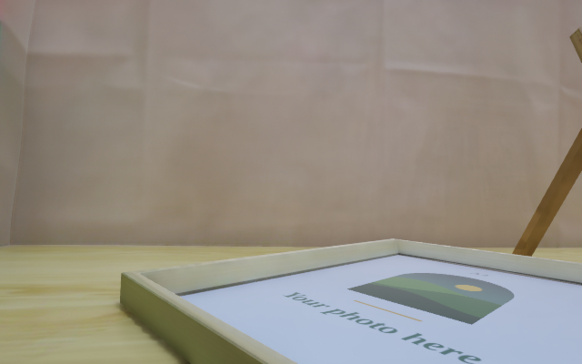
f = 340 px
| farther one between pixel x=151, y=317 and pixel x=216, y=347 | pixel x=151, y=317 |
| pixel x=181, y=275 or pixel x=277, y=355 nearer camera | pixel x=277, y=355 |
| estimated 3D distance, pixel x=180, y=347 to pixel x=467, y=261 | 11.7 inches |
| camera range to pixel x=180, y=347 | 5.7 inches |
